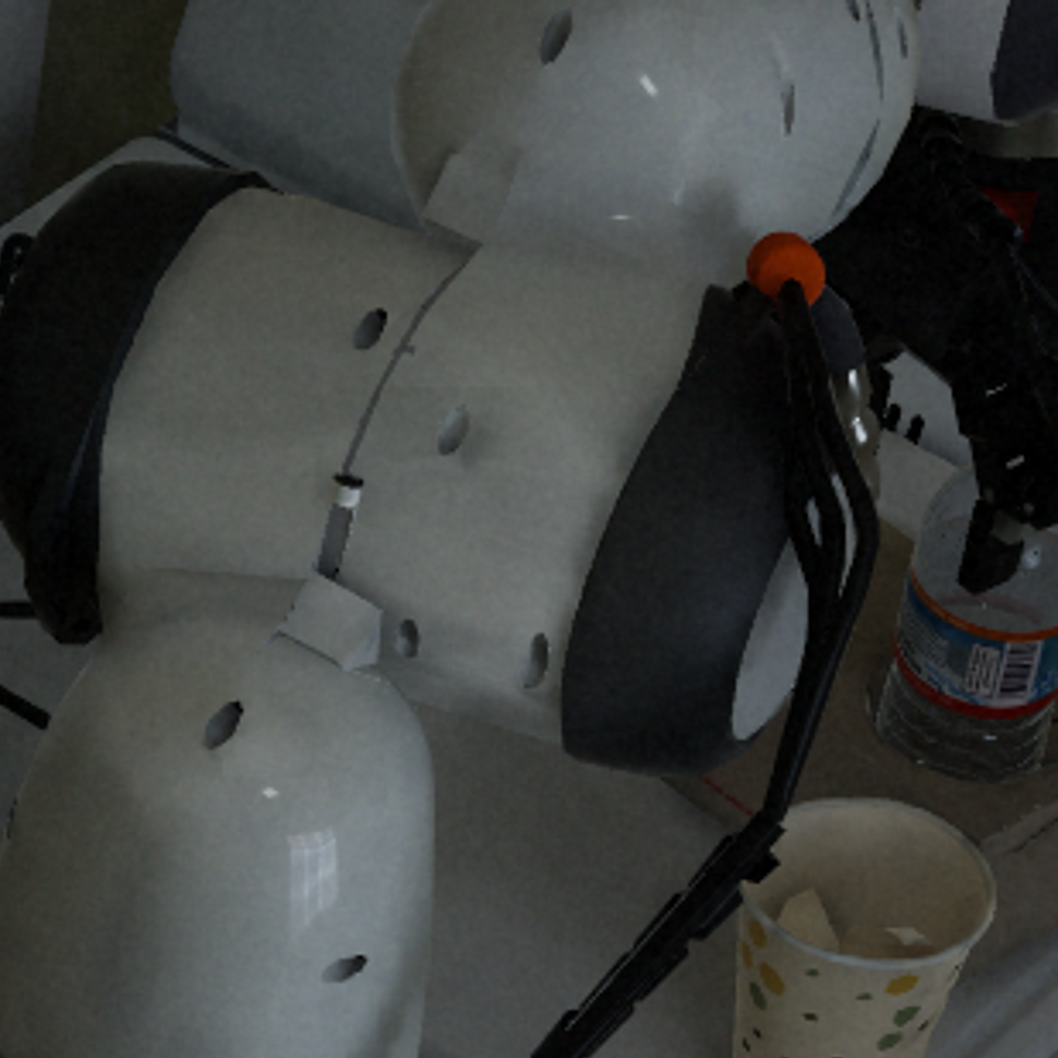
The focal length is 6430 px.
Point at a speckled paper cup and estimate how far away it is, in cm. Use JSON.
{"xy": [850, 1046], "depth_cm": 218.8}
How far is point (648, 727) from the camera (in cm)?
152.3
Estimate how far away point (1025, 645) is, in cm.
226.7
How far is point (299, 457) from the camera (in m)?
1.519
